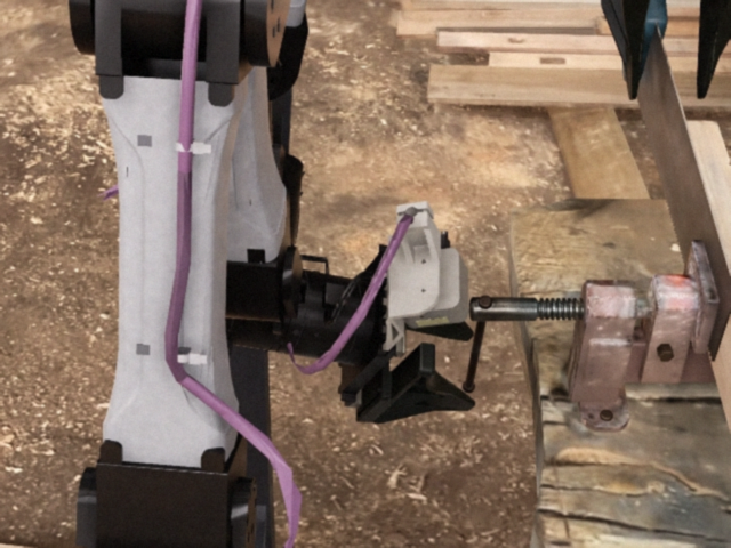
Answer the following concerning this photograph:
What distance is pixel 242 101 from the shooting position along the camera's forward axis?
0.724 m

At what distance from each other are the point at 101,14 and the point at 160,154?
0.069 meters

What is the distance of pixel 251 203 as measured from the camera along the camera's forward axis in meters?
0.854

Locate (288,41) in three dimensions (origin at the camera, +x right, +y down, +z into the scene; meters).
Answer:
(-0.055, -0.166, 1.089)

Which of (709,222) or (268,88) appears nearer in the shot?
(709,222)

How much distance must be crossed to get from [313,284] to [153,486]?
265 mm

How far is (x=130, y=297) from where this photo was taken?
28.87 inches

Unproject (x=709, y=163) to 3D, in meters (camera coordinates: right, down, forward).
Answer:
(0.232, -0.074, 1.029)

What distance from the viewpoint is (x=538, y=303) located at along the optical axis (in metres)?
0.982

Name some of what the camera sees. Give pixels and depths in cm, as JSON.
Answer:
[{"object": "blue handled handsaw", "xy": [667, 128], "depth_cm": 108.7}]

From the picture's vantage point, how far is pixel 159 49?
0.700 meters

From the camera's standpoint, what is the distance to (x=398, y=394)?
1001mm

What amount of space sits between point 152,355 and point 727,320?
37.5 cm

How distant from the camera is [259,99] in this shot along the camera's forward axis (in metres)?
0.819

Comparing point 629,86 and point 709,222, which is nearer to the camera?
point 709,222

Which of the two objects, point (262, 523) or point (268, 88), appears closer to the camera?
point (262, 523)

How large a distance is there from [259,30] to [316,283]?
0.331 m

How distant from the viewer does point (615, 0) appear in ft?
3.544
